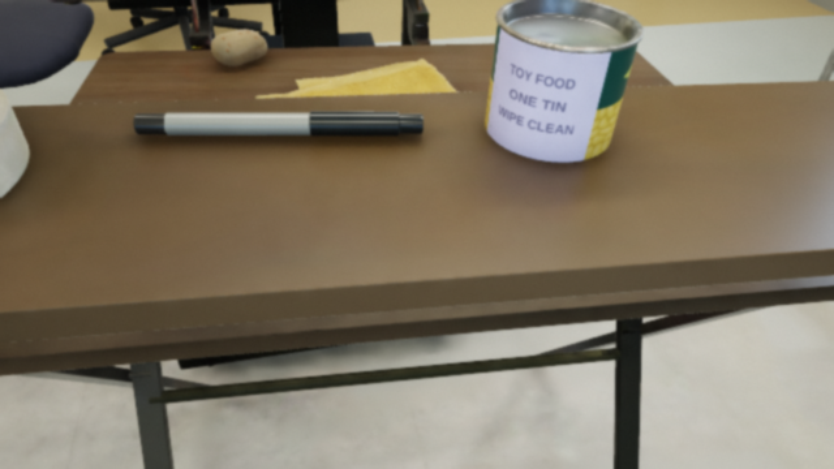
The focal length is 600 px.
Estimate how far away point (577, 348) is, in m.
0.987
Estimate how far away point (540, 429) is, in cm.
112.4
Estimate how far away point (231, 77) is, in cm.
63.7
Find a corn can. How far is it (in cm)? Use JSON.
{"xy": [575, 68], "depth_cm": 25.3}
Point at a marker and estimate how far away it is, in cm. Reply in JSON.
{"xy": [172, 120], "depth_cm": 28.0}
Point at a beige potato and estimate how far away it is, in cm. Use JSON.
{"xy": [243, 51], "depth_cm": 64.3}
